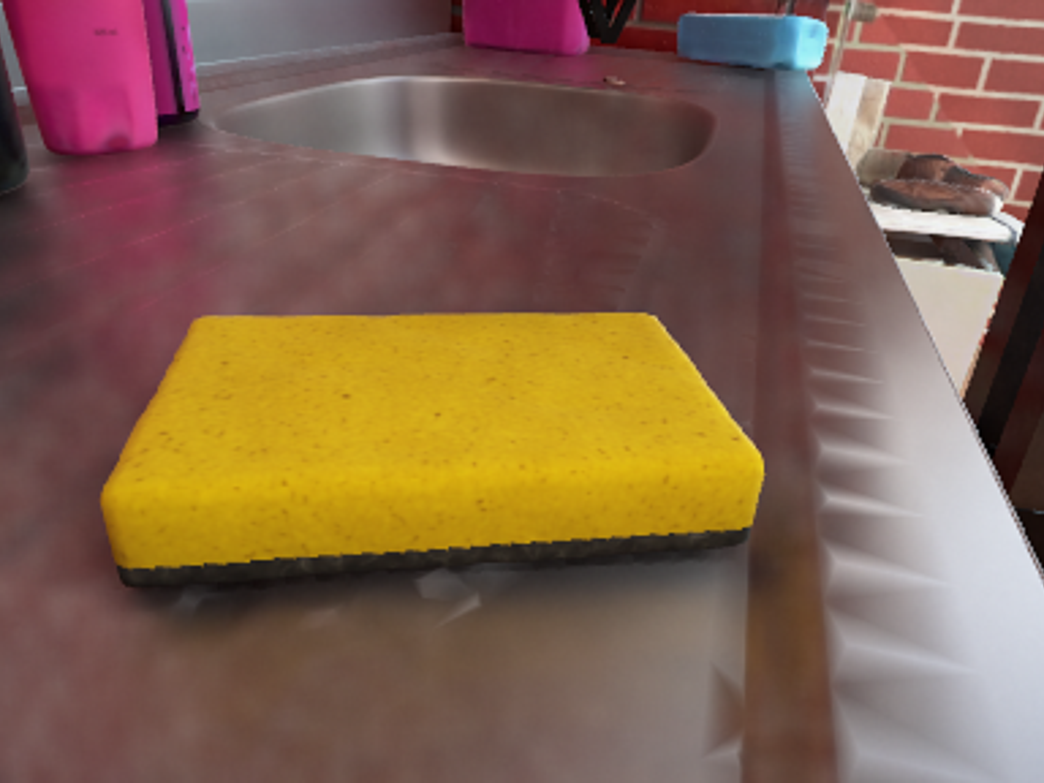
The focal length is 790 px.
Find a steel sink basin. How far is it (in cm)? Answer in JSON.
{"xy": [466, 115], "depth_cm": 80.9}
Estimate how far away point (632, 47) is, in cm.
114.0
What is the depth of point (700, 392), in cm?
16.2
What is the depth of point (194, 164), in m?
0.39
